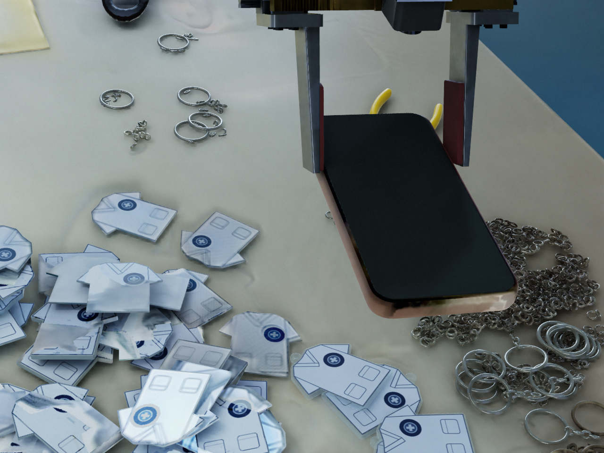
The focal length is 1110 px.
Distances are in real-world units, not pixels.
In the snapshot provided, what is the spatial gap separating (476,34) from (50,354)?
28.6 centimetres

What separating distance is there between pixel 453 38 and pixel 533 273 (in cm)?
20.9

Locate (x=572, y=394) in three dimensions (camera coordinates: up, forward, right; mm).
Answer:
(-98, 651, 158)

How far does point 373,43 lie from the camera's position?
0.948 meters

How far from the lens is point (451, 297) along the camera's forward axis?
1.648 feet

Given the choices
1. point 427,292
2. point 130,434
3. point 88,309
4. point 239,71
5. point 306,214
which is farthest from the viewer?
point 239,71

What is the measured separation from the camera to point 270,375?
2.083ft

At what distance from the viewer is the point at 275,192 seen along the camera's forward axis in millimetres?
772

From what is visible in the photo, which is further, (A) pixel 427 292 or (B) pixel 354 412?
(B) pixel 354 412

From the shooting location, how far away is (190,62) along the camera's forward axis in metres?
0.891

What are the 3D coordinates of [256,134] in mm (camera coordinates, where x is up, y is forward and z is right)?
(68, 824, -34)

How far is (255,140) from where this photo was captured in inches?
32.19

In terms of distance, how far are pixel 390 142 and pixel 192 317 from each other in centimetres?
16.6

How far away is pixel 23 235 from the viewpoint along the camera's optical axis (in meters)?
0.708

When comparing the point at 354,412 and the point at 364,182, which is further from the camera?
the point at 354,412

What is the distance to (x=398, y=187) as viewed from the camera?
1.840 feet

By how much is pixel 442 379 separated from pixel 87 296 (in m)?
0.212
